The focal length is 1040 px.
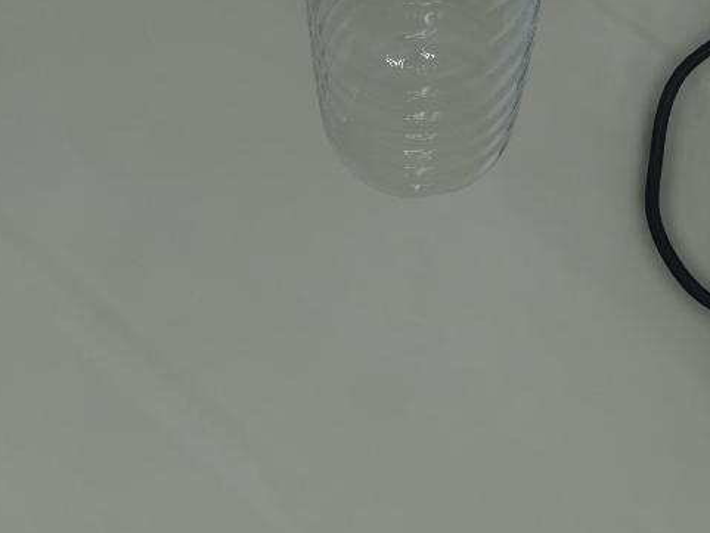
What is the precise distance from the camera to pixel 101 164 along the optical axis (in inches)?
18.88

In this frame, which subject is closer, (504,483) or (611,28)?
(504,483)

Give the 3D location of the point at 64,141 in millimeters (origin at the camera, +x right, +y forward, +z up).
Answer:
(-138, 485, 59)

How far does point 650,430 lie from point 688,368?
0.102 ft

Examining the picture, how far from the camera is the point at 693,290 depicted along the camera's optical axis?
442mm

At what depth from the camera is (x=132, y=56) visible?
0.501 metres

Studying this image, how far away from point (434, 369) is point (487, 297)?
3.9 cm

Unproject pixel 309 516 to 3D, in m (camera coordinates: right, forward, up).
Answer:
(-0.018, 0.419, -0.099)

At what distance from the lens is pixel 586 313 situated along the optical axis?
0.445 m

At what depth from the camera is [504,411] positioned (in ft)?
1.416

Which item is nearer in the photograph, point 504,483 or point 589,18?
point 504,483

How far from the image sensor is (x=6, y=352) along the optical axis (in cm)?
44.8

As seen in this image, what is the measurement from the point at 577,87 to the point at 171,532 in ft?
0.873

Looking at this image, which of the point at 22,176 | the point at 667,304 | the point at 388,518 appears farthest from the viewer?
the point at 22,176

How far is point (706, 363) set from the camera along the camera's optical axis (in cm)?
43.6

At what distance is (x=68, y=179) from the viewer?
477 mm

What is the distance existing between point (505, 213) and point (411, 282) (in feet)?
0.174

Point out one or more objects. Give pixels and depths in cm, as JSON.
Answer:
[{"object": "clear water bottle", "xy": [446, 16], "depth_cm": 33.2}, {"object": "black kettle cord", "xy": [695, 294], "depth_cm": 44.1}]
